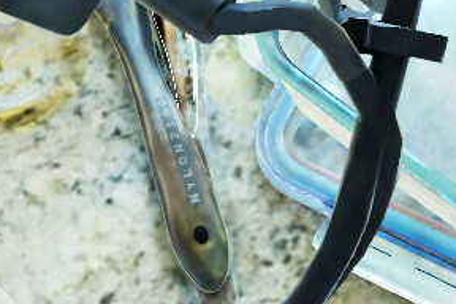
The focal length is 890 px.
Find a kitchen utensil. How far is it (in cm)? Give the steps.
Position in the image: (192, 189)
Edge pixels: (144, 142), (188, 127)
Size in pixels = √((188 - 144)² + (142 - 127)²) = 46 px
Physical size ≈ 2.0 cm
Distance = focal length · physical size / size in pixels = 890 · 2.0 / 46 = 38.7 cm
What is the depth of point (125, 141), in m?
0.415
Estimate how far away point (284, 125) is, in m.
0.411
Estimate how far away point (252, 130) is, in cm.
41.9
